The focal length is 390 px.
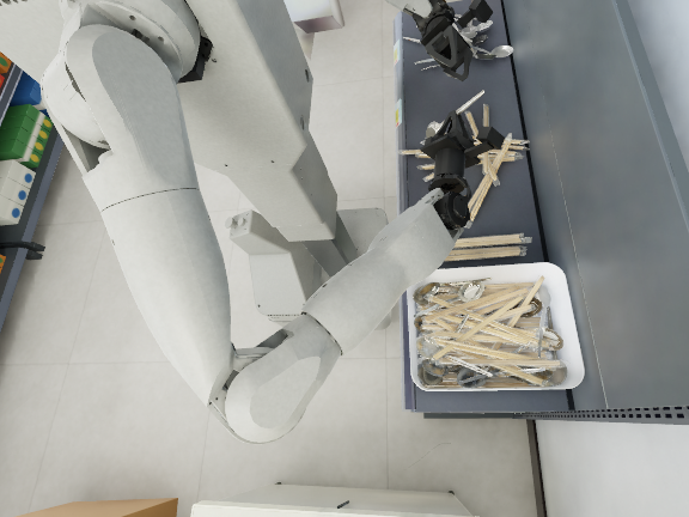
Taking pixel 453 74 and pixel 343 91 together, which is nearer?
pixel 453 74

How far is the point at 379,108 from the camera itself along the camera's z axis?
219.5 cm

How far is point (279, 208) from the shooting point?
1.024 m

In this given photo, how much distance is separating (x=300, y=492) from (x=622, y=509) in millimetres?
1019

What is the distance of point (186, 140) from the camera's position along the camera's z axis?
0.498m

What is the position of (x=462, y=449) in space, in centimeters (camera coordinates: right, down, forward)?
(46.4, 74.8, 150.3)

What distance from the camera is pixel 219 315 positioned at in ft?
1.598

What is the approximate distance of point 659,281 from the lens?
0.425 m

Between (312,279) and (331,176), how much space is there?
776 mm

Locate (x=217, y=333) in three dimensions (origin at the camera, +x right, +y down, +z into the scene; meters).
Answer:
(-0.153, 0.090, 0.484)

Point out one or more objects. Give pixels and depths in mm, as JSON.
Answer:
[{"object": "white bin", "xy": [565, 322], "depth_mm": 733}]

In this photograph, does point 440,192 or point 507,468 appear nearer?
point 440,192

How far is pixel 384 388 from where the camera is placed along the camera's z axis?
1.653m

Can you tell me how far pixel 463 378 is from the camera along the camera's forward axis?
769mm

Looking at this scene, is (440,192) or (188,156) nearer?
(188,156)

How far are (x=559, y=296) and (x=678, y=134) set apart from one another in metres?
0.350

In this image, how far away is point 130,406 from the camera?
74.35 inches

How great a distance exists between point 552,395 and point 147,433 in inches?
69.24
